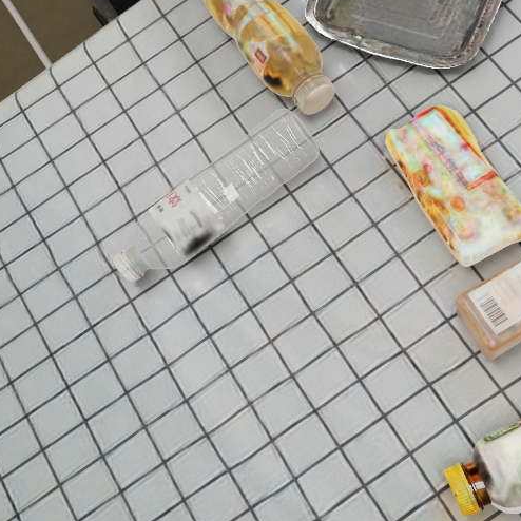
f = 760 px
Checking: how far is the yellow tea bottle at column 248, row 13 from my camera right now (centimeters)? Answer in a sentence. By my estimate, the yellow tea bottle at column 248, row 13 is 74.5 centimeters from the camera.
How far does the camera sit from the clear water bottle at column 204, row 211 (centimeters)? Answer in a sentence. From the lens, the clear water bottle at column 204, row 211 is about 69.5 centimeters away.
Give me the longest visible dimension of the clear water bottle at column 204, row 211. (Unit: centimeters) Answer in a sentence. At full length, the clear water bottle at column 204, row 211 measures close to 20.8 centimeters.
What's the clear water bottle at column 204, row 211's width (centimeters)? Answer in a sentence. A grasp on the clear water bottle at column 204, row 211 requires a jaw opening of about 5.8 centimeters.
